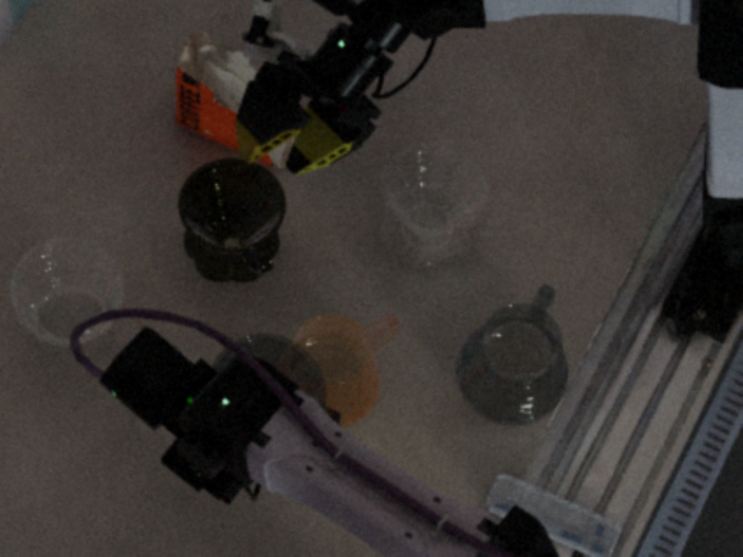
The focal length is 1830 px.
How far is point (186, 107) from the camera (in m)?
1.90
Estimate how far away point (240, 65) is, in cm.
186.0
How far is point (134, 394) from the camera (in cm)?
138.7
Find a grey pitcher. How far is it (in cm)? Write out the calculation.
Pixel: (505, 370)
Endpoints: (501, 308), (521, 425)
Apparent size = √((521 - 501)² + (425 - 308)²) = 119 px
True size ≈ 11.7 cm
Distance = focal length · true size / apparent size = 1830 · 11.7 / 119 = 179.9 cm
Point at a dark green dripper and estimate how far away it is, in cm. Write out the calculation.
Pixel: (212, 211)
Endpoints: (232, 157), (232, 279)
Apparent size = 279 - 157 = 122 px
True size ≈ 12.3 cm
Distance = focal length · true size / apparent size = 1830 · 12.3 / 122 = 184.5 cm
